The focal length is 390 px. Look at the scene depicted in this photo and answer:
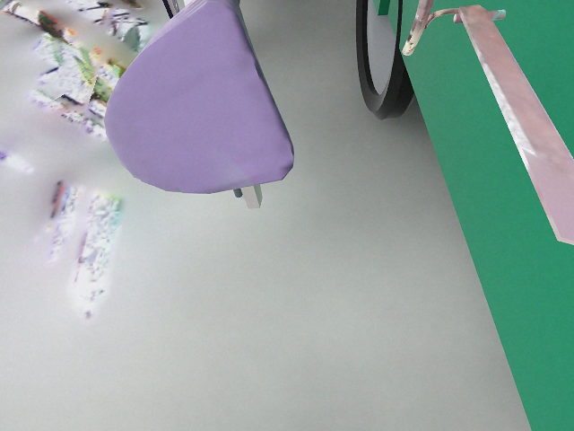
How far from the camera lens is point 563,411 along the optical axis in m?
0.416

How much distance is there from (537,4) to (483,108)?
14.7 cm

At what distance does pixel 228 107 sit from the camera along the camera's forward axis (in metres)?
0.310

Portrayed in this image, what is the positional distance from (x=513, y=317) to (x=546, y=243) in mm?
125

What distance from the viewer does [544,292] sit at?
0.434m

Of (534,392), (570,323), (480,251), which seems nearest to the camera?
(570,323)

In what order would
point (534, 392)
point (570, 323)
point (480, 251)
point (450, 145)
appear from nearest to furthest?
point (570, 323) → point (534, 392) → point (480, 251) → point (450, 145)

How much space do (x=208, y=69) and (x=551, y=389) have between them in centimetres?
48.8

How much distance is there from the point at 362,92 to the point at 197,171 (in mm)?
1063

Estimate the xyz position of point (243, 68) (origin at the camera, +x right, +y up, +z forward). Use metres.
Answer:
(-0.032, 0.108, 0.287)

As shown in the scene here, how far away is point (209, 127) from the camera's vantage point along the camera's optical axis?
33.5cm

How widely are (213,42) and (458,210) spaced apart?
502 millimetres

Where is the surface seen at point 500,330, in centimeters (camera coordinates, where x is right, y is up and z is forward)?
(29.3, -15.8, 53.4)

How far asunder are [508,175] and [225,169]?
363mm

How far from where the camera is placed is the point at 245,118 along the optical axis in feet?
0.994

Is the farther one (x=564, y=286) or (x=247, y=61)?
(x=564, y=286)

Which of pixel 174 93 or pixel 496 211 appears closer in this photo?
pixel 174 93

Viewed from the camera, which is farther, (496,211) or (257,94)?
(496,211)

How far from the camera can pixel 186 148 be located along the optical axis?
1.213 feet

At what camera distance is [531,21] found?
1.399 feet

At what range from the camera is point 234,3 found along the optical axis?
304mm

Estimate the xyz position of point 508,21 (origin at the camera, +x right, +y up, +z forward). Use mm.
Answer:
(266, 233, 470)

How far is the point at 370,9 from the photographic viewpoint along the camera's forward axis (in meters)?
1.149
